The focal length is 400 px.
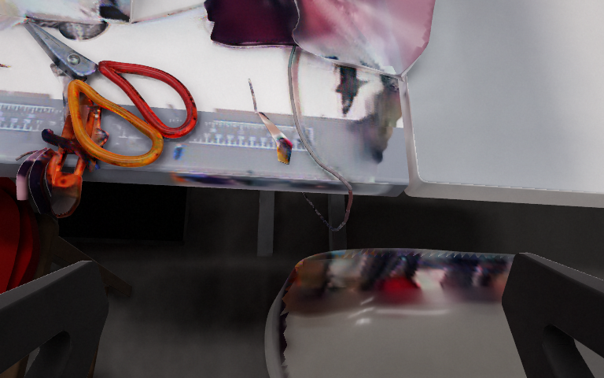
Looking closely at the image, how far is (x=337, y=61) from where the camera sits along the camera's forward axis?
39.9 cm

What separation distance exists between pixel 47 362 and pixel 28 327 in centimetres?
1.4

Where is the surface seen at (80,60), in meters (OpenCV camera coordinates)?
(-0.197, -0.114, 0.356)

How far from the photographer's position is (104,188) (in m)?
1.005

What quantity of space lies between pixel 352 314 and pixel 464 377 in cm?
21.4

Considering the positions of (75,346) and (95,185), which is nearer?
(75,346)

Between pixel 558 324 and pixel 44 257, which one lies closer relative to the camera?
pixel 558 324

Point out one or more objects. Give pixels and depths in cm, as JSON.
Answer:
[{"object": "thin grey cable", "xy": [292, 103], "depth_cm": 38.0}, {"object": "orange thread snips", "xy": [58, 180], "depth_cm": 31.7}, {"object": "scissors", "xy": [82, 66], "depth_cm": 35.4}]

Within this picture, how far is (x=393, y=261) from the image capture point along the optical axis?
65.8 centimetres

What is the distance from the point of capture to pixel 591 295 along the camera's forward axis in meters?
0.062

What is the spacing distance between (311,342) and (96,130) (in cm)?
44.0

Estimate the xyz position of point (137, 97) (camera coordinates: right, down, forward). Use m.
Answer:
(-0.144, -0.080, 0.349)

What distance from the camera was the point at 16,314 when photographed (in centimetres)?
6.2

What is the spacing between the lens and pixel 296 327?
25.07 inches

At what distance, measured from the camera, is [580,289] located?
2.52 inches

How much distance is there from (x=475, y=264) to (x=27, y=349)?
28.44 inches

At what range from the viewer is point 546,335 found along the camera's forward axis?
74 millimetres

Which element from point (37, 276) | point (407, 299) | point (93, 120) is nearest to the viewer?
point (93, 120)
